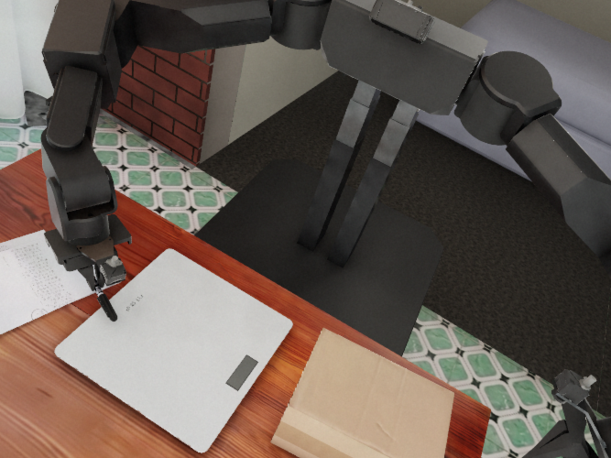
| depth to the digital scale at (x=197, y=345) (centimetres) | 77.6 |
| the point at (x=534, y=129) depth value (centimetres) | 79.9 |
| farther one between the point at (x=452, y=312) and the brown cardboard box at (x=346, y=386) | point at (x=452, y=312) |
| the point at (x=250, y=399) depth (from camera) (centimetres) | 75.7 |
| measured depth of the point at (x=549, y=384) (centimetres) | 157.9 |
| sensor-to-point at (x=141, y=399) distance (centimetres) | 69.5 |
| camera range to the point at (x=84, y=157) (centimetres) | 65.7 |
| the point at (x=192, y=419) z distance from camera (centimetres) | 69.4 |
